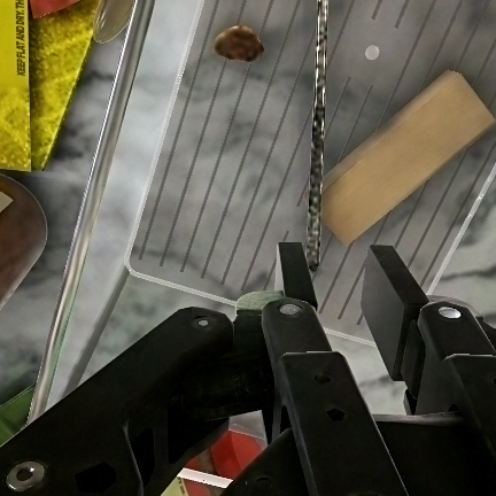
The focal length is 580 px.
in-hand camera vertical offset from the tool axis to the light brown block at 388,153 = 18 mm up
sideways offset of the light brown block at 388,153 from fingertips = 32 mm to the right
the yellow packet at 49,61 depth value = 227 mm
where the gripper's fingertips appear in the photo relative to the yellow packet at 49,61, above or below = below
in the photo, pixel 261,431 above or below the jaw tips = below
